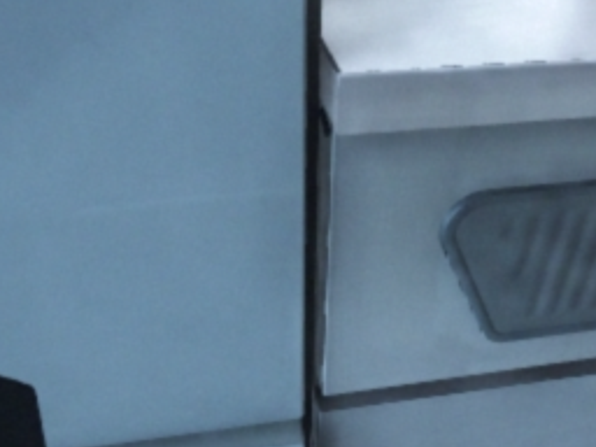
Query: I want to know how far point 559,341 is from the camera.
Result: ~15.3 cm
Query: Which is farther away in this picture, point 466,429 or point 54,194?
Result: point 466,429
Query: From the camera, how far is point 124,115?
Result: ~9.6 cm
